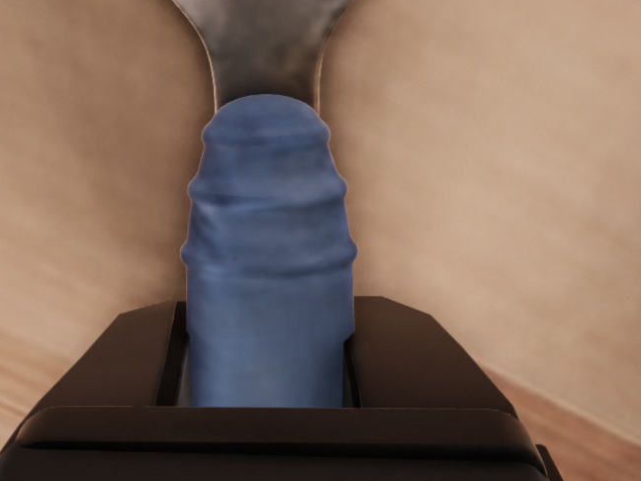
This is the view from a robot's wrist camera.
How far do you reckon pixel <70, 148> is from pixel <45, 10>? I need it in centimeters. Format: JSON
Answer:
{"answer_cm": 1.9}
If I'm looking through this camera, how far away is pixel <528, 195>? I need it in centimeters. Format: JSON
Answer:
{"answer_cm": 11.7}
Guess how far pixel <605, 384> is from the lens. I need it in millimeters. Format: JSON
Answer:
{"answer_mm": 133}
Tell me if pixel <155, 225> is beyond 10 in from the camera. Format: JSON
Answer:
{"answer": false}
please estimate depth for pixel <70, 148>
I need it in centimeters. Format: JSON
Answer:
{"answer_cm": 11.1}
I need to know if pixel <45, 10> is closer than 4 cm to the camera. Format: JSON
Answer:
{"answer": false}
